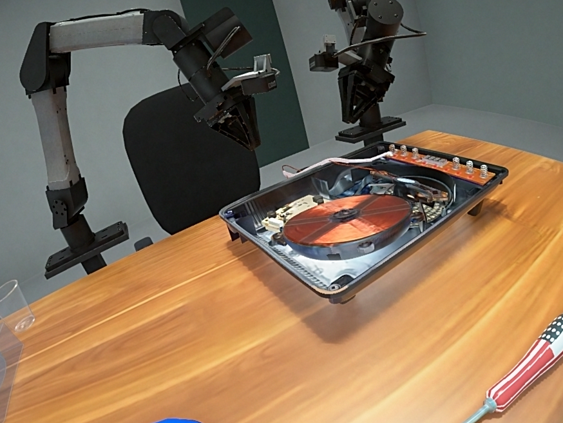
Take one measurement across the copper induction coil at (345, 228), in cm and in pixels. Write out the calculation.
Actual span ≈ 15.3 cm
Edge pixels: (281, 245), (412, 212)
Apparent span = √((412 − 281)² + (245 − 212)²) = 135 px
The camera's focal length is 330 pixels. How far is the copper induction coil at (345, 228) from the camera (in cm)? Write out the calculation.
Depth = focal length × actual span / apparent span = 330 × 15.3 / 135 = 37.4 cm
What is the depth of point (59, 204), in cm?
54.9
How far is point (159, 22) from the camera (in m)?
0.407
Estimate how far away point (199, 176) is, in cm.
101.2
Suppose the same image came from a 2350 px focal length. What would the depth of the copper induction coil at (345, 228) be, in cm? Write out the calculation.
Depth = focal length × actual span / apparent span = 2350 × 15.3 / 135 = 266.3 cm
